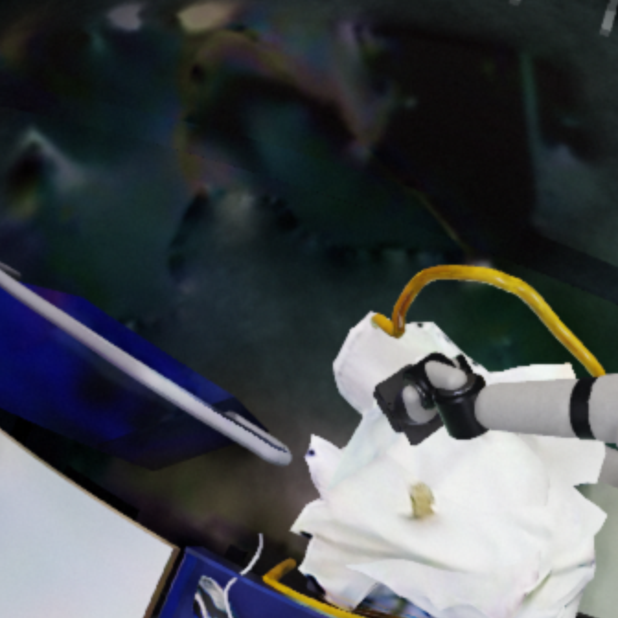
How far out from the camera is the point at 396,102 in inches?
83.34

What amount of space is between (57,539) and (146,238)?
1.350m

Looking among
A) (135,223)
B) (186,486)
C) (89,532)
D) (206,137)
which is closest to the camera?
(89,532)

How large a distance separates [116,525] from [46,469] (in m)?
0.177

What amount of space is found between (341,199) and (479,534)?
53.98 inches

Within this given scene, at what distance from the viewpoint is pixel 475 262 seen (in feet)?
5.790

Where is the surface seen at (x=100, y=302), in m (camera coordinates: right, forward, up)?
(-0.771, 1.911, 0.032)

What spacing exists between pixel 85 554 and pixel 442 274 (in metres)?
0.756

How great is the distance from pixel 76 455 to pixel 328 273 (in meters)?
1.055

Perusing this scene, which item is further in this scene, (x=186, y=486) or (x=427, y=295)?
(x=427, y=295)

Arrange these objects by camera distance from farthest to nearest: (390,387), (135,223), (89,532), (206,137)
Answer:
(206,137)
(135,223)
(89,532)
(390,387)

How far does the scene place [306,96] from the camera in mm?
2192

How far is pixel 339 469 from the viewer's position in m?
0.865

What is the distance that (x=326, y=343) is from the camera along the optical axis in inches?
67.67

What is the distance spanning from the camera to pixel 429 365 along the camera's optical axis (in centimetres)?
62.7

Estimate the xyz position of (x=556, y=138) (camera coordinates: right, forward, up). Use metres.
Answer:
(0.965, 1.949, 0.703)

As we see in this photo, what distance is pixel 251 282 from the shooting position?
1.849 metres

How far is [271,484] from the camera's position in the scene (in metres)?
1.559

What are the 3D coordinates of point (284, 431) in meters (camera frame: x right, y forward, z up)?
(-0.080, 1.621, -0.368)

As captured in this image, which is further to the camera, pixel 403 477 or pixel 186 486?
pixel 186 486

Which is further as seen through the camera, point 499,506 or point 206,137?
point 206,137

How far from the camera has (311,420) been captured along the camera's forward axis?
1622 mm

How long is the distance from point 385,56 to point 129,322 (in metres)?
1.560
